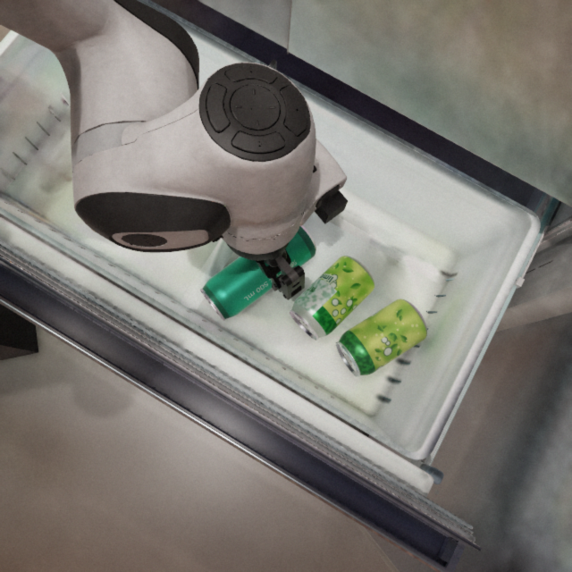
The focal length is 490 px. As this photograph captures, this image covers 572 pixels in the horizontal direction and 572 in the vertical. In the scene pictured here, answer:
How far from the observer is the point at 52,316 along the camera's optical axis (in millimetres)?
510

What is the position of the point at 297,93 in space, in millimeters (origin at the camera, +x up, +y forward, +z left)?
(124, 318, -7)

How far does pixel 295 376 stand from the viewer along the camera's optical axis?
0.65m

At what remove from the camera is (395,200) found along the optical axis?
71.5 cm

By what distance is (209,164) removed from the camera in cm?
30.8

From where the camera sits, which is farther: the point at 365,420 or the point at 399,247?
the point at 399,247

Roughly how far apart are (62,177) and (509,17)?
2.055 ft

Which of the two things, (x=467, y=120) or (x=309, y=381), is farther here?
(x=309, y=381)

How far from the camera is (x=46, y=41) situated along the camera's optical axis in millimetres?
331

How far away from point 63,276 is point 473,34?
439mm

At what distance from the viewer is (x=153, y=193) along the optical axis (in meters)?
0.33

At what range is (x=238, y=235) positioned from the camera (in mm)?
420

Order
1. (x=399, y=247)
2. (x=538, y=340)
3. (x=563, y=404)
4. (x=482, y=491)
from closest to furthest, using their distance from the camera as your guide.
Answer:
(x=563, y=404), (x=482, y=491), (x=538, y=340), (x=399, y=247)

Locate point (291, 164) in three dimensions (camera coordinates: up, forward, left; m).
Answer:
(0.078, 0.315, -0.004)

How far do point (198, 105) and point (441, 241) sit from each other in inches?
20.62

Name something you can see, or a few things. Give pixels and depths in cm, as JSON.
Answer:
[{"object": "green drink can", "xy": [332, 287], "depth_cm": 65.4}]

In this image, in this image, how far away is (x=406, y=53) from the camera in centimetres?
44.0

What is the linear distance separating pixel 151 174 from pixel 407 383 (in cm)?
46.6
